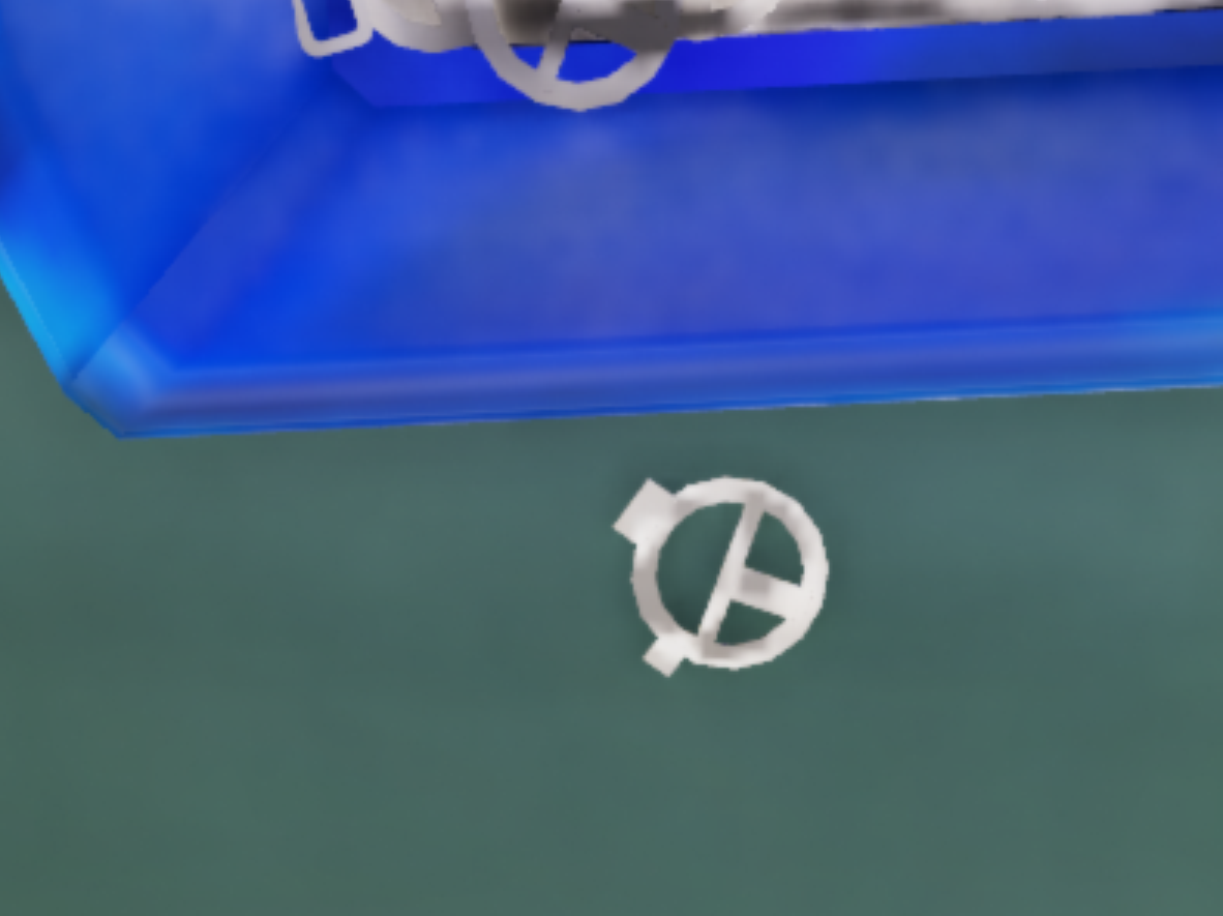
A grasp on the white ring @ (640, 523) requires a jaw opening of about 0.6 in.
